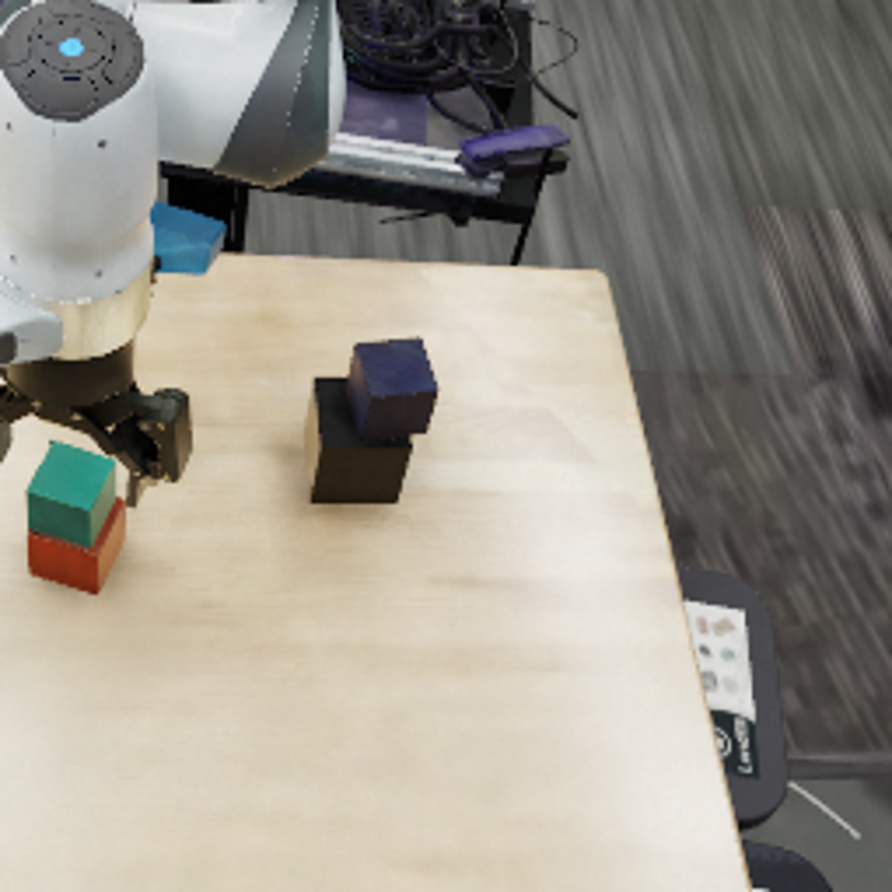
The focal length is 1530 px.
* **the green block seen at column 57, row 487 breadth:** 6 cm.
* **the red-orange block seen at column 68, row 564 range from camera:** 102 cm.
